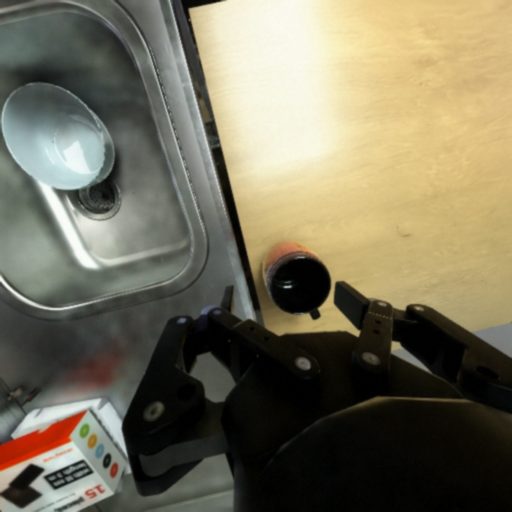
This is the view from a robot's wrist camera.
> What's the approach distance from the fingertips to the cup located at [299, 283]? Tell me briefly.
6.5 inches ahead.
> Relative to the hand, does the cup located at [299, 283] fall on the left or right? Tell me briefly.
Confirmed: right.
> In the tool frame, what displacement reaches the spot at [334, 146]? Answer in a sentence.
Measured from the fingertips in gripper coordinates, the spot at [334, 146] lies 4.7 inches to the right, 6.5 inches up and 7.2 inches forward.
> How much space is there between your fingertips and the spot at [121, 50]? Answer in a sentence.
It's 17.7 inches.
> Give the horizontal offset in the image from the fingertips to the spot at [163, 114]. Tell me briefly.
5.9 inches to the left, more or less.
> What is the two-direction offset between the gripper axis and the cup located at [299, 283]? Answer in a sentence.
It's 2.7 inches to the right and 2.7 inches down.
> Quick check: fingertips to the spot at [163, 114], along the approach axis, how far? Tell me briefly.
Looks like 7.2 inches.
